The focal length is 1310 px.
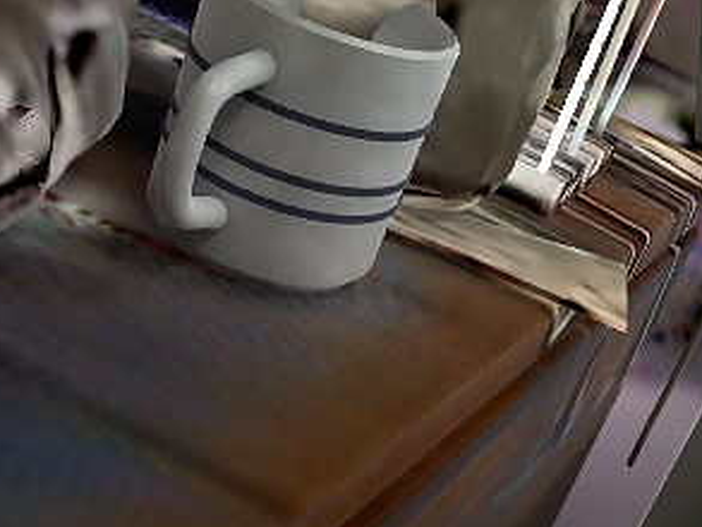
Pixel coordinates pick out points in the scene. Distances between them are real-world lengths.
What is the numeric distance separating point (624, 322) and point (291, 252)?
0.494 ft

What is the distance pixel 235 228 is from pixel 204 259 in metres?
0.02

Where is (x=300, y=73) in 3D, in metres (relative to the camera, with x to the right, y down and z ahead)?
(-0.015, -0.057, 0.391)

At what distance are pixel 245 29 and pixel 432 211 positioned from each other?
15.3cm

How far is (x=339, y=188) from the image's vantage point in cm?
41.0

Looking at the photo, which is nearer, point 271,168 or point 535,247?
point 271,168

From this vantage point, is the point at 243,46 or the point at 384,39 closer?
the point at 243,46

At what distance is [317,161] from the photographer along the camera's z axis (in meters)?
0.40

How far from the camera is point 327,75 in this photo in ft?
1.28

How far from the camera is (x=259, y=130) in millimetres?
401

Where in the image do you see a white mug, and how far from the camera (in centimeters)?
[312, 197], 41.0 centimeters

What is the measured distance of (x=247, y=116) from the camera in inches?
15.78

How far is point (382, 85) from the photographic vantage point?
15.60 inches

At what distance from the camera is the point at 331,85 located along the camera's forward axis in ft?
1.29

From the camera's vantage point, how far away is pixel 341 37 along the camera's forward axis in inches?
15.22

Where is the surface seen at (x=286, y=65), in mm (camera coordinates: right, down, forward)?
(-19, -59, 391)

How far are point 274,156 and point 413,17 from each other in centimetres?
8.4

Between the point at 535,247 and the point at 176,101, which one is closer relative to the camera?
the point at 176,101
